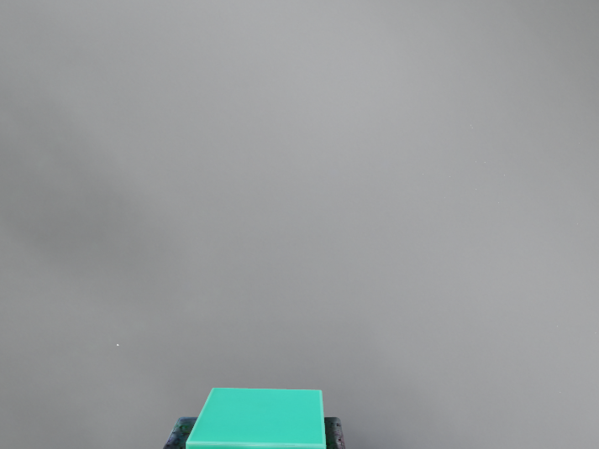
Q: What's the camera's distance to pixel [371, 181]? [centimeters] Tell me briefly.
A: Roughly 27.2 centimeters from the viewpoint.
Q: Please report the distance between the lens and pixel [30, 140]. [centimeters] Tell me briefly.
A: Somewhere near 27.3 centimeters.
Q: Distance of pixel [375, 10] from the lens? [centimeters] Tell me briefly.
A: Looks like 26.5 centimeters.
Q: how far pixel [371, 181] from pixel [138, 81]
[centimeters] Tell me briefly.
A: roughly 13.9 centimeters
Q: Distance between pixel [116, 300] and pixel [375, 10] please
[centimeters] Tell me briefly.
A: 21.5 centimeters
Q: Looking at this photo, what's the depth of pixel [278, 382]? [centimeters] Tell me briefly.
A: Its depth is about 28.0 centimeters.
